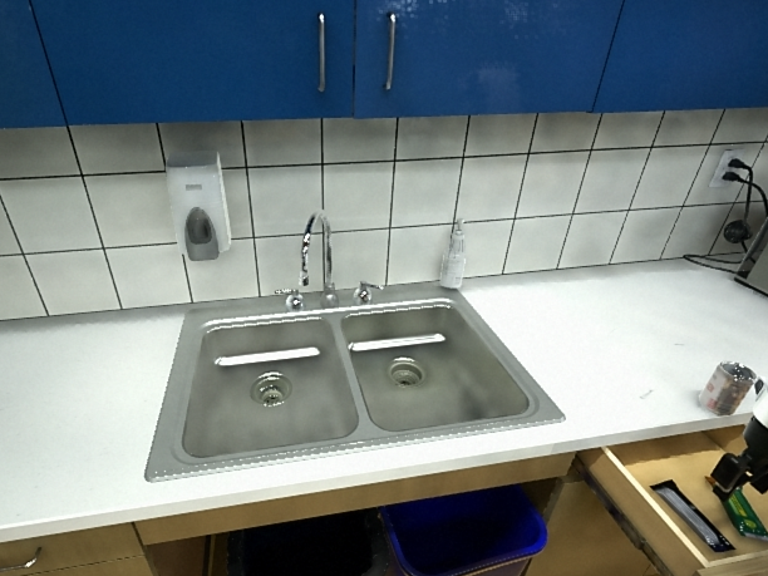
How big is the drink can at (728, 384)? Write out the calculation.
Actual span ≈ 11.4 cm
Edge pixels: (712, 412), (741, 364)
Apparent span = √((741 − 712)² + (412 − 364)²) = 56 px
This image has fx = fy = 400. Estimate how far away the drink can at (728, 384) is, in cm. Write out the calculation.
Distance = focal length × actual span / apparent span = 400 × 11.4 / 56 = 81.4 cm
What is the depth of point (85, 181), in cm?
102.0
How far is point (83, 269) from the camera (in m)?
1.126
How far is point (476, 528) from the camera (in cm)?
127.3
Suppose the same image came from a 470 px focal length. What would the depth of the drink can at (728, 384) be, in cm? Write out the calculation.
Distance = focal length × actual span / apparent span = 470 × 11.4 / 56 = 95.7 cm
